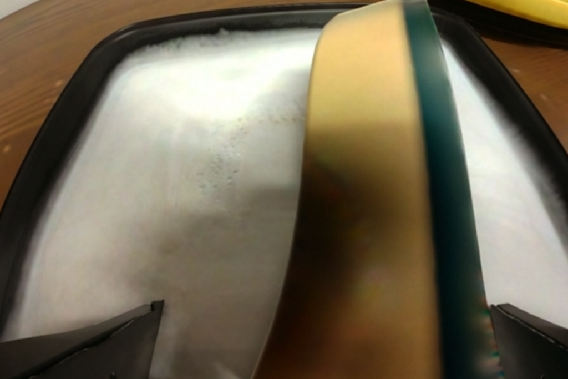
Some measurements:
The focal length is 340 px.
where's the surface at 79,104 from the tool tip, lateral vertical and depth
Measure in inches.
4.2 to the left, 2.2 up, 1.8 forward

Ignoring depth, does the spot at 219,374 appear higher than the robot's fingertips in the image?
no

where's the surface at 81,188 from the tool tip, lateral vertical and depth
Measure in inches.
3.5 to the left, 1.2 up, 0.7 forward

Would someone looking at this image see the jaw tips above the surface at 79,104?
no

